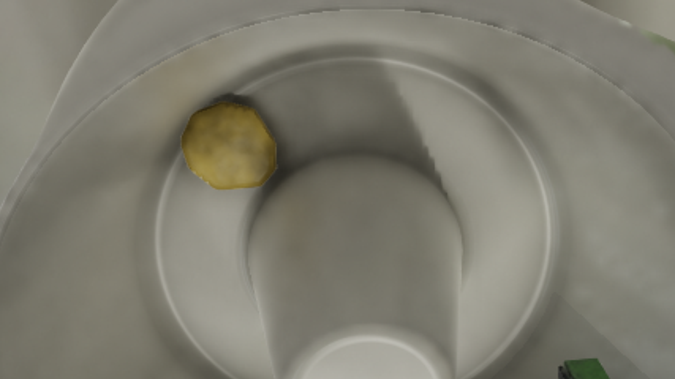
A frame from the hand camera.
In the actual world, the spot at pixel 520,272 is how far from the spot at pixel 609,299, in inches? ~1.3 inches.
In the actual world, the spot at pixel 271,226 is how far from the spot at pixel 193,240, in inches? ~1.4 inches.
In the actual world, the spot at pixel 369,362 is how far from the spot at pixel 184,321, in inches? ~3.9 inches.
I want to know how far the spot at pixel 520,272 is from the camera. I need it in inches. ~8.6 inches.
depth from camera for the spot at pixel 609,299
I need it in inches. ~7.6 inches.
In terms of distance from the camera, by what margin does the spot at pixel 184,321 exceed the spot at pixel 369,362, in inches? ~3.1 inches.
